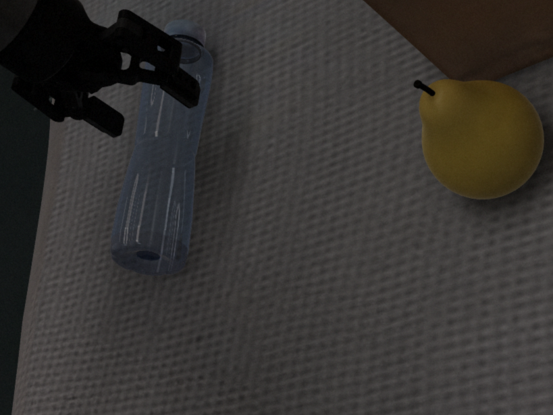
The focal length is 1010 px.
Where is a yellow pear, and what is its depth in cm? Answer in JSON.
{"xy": [498, 132], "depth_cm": 60.6}
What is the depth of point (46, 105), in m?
0.851
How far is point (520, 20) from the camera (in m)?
0.647
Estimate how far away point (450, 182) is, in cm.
63.5
